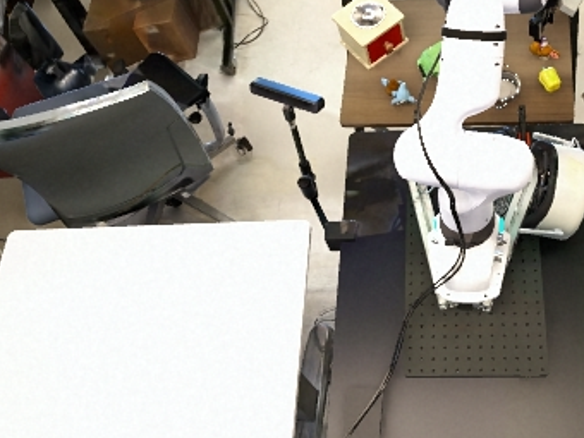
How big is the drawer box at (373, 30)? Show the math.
True size ≈ 18.1 cm
Opposite edges: (352, 1), (390, 54)
Apparent size = √((390 - 352)² + (54 - 1)²) = 65 px
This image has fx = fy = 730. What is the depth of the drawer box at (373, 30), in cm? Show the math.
Distance from the camera = focal length · true size / apparent size = 730 · 18.1 / 65 = 203.3 cm
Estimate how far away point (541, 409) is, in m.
1.51
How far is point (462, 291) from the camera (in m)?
1.57
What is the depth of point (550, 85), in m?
1.93
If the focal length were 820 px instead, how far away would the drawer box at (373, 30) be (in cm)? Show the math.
Distance from the camera = focal length · true size / apparent size = 820 · 18.1 / 65 = 228.3 cm
